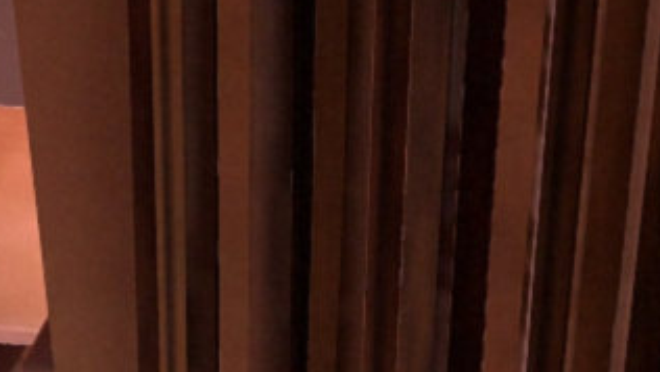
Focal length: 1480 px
- Can you tell if pixel (596, 201) is more than 9cm away from the camera?
a: No
b: Yes
- b
- Can you tell if pixel (539, 345) is more than 8cm away from the camera?
a: Yes
b: No
- a
- Can you tell if pixel (255, 279) is more than 7cm away from the camera?
a: No
b: Yes
- b
- Can you tell if pixel (475, 214) is more than 9cm away from the camera?
a: No
b: Yes
- b
